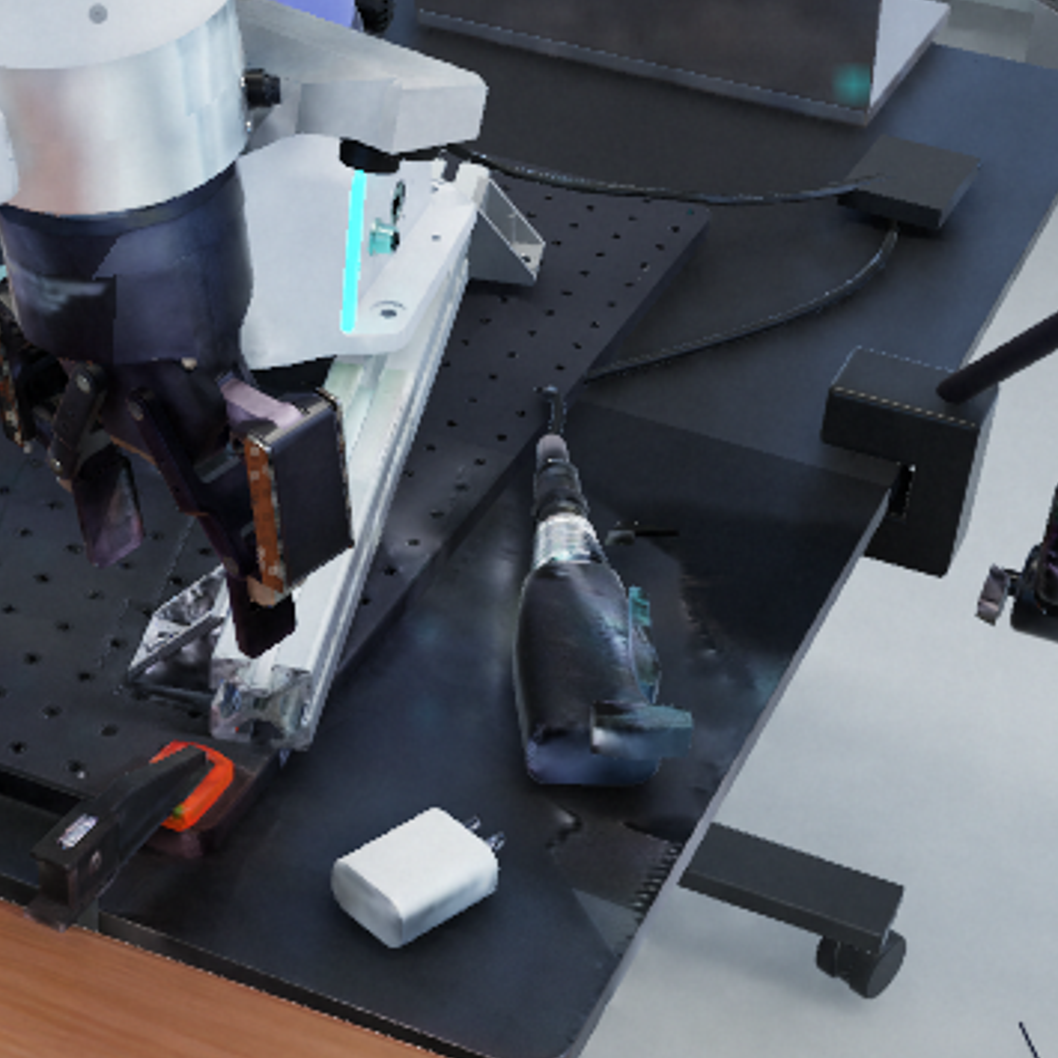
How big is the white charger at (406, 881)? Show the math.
Real size ~ 5.4 cm
Endpoints: (350, 914), (479, 839)
Apparent size = sqrt((479 - 350)**2 + (914 - 839)**2) = 149 px
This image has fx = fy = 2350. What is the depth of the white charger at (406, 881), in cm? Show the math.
Depth = focal length * real size / apparent size = 2350 * 5.4 / 149 = 85.2 cm
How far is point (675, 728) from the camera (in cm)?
89.3
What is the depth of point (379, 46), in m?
0.726
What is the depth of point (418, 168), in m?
1.141
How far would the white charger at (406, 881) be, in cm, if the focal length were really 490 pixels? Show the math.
Depth = focal length * real size / apparent size = 490 * 5.4 / 149 = 17.8 cm
